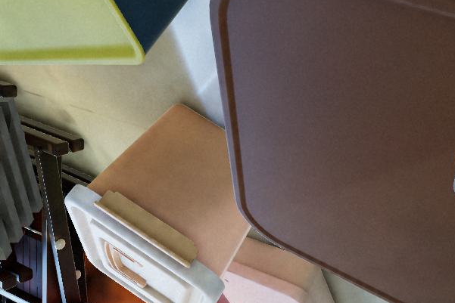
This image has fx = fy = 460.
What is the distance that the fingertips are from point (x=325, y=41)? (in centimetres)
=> 13.2cm, roughly.
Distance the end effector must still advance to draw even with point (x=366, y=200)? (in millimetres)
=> Around 153mm forward.
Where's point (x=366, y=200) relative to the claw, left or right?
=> Right for point (x=366, y=200).
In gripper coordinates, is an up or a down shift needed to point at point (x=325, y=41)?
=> Go down.
